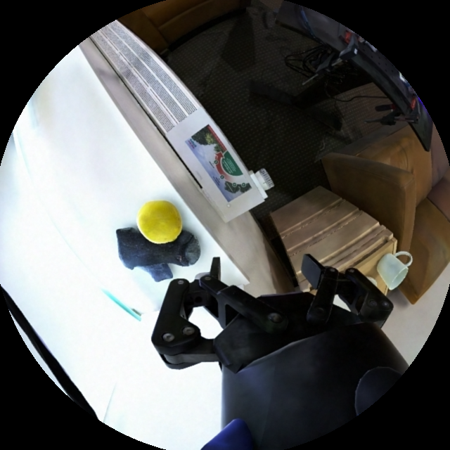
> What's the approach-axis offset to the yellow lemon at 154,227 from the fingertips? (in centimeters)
About 5.2 cm
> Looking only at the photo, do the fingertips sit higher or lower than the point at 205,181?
Lower
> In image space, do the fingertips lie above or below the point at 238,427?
Above
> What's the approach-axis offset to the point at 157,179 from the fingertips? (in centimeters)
About 10.1 cm
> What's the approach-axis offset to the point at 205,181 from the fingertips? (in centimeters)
About 27.1 cm
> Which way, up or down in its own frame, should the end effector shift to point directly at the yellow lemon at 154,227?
Up
